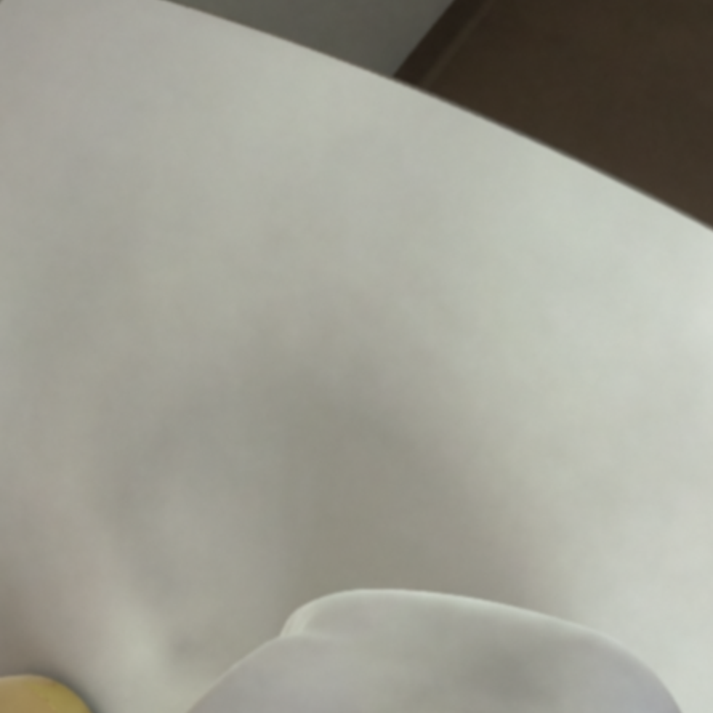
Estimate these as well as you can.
* **farther from viewpoint point 699,510 vs point 138,24:** point 138,24
* **farther from camera (point 454,252 vs point 678,31):** point 678,31
* **3D distance between point 82,197 and point 193,295:** 12.3 cm
